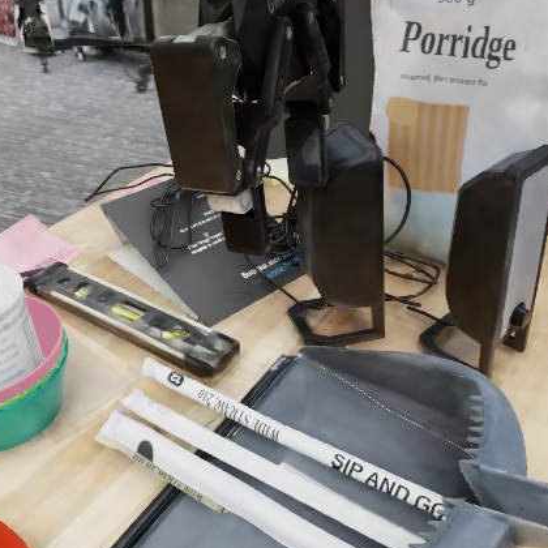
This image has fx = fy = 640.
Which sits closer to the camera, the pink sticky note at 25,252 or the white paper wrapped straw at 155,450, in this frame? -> the white paper wrapped straw
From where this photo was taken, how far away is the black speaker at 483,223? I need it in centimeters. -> 44.5 cm
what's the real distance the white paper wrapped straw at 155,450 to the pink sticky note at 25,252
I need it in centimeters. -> 31.7 cm
